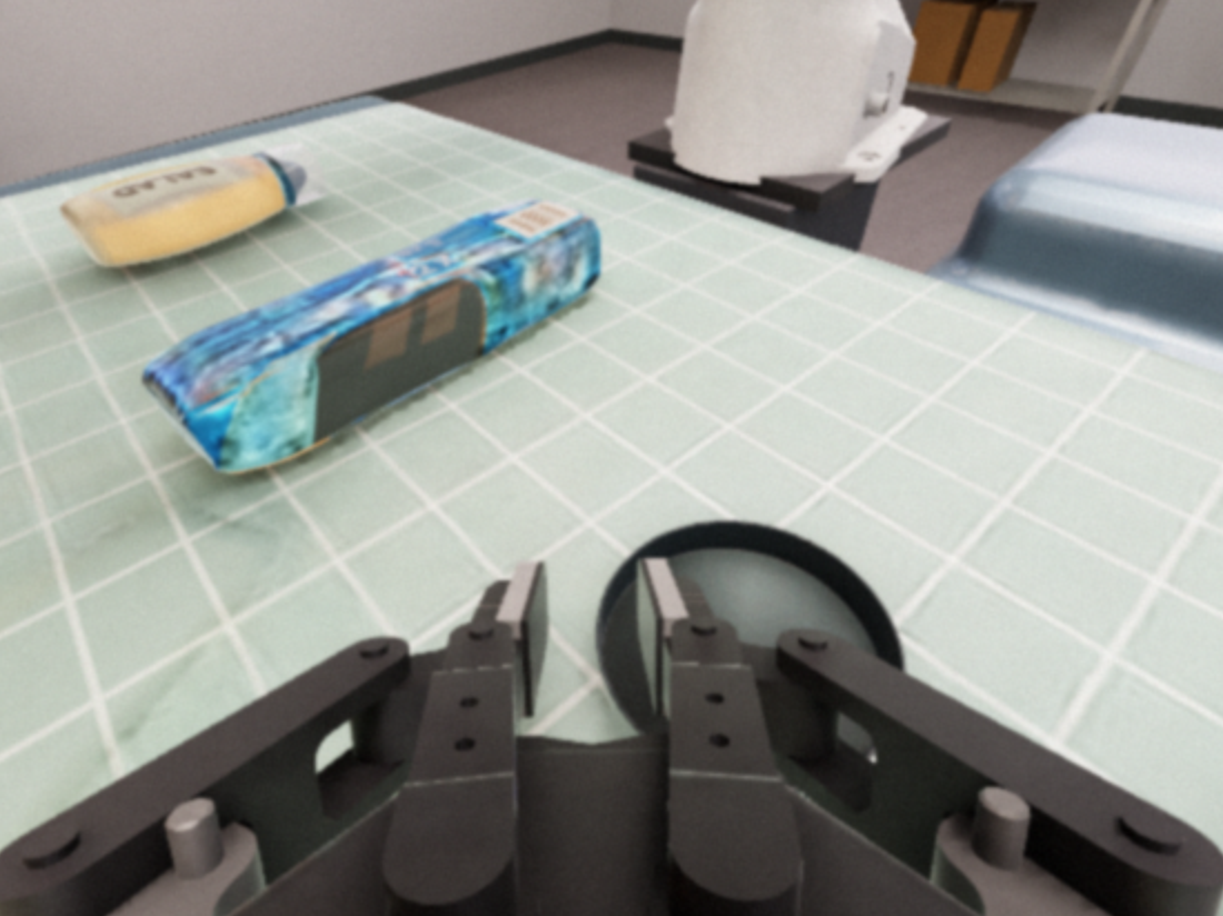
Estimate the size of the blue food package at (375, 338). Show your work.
Real size ≈ 20.9 cm
Edge pixels: (171, 425), (600, 244)
Apparent size = √((600 - 171)² + (425 - 244)²) = 466 px
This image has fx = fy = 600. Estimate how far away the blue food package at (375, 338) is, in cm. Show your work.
Distance = focal length × real size / apparent size = 600 × 20.9 / 466 = 26.9 cm
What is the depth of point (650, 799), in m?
0.073
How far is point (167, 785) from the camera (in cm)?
7.6
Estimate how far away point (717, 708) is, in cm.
8.0
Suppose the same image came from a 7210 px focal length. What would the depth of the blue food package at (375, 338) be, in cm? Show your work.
Distance = focal length × real size / apparent size = 7210 × 20.9 / 466 = 323.4 cm
